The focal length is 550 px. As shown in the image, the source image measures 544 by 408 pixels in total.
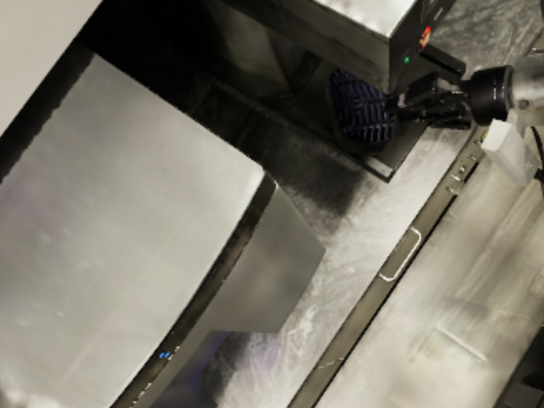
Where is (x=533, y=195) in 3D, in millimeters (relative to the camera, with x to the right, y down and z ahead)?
(740, -24, 1588)

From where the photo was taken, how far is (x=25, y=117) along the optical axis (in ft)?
1.699

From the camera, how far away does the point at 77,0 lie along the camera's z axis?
451 mm

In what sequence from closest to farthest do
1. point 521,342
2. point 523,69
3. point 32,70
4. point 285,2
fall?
point 32,70, point 285,2, point 523,69, point 521,342

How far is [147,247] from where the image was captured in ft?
1.509

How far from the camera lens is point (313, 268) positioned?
2.661 feet

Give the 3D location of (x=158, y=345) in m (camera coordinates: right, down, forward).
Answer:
(-0.090, 0.113, 0.439)

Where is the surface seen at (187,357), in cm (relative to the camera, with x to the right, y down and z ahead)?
(-7.9, 14.3, 51.4)

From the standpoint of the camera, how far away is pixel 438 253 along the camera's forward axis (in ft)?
5.256

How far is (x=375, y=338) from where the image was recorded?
5.191 ft

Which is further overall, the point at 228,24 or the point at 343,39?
the point at 228,24

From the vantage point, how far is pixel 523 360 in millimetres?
1407

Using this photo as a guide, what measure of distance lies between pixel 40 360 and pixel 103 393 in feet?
0.213

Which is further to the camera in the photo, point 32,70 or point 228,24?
point 228,24

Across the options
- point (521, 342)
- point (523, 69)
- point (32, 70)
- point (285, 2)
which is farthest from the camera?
point (521, 342)

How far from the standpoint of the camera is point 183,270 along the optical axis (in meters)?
0.448

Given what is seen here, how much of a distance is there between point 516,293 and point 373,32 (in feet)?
4.285

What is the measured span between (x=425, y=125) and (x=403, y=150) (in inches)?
1.99

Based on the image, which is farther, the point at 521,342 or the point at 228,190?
the point at 521,342

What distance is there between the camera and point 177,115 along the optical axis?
0.483m

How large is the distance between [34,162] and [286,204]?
241 mm

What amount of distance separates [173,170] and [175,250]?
69 mm

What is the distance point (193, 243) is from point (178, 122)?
0.361 feet
